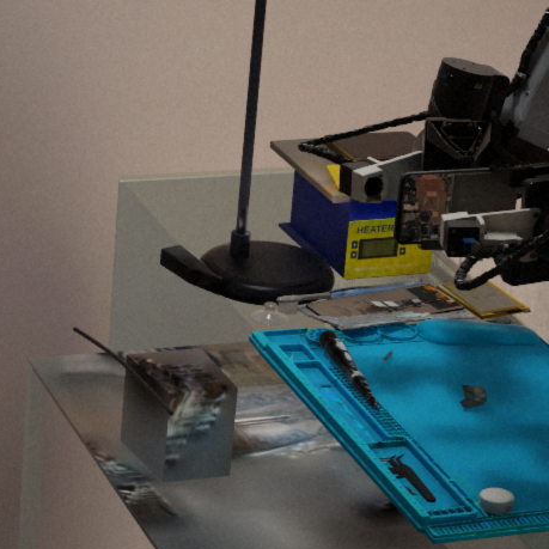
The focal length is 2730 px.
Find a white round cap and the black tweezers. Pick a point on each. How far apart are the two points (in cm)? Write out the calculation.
White round cap: at (489, 499), depth ~ 250.6 cm
Black tweezers: at (407, 471), depth ~ 256.9 cm
Gap across the image ~ 7.3 cm
Depth gap = 256.9 - 250.6 = 6.3 cm
Total distance = sqrt(gap across the image**2 + depth gap**2) = sqrt(7.3**2 + 6.3**2) = 9.6 cm
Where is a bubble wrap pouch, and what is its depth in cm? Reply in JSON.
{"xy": [341, 325], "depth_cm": 286.0}
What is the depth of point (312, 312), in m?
2.910
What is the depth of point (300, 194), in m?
3.121
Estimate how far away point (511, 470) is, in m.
2.593
